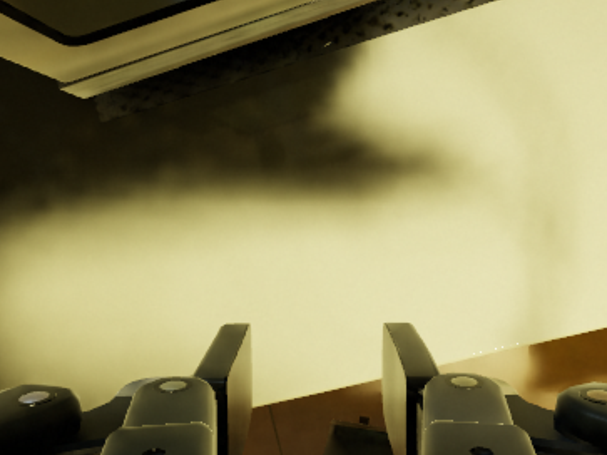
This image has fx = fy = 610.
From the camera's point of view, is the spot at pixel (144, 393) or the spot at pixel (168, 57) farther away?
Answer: the spot at pixel (168, 57)
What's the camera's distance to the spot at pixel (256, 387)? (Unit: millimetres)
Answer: 363 mm
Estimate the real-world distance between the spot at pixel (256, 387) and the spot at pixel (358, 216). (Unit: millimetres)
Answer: 117 mm
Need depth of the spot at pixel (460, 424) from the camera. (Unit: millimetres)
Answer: 70 mm
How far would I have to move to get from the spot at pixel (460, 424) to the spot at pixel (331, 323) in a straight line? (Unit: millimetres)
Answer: 287 mm
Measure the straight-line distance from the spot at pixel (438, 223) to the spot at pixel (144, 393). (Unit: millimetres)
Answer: 274 mm
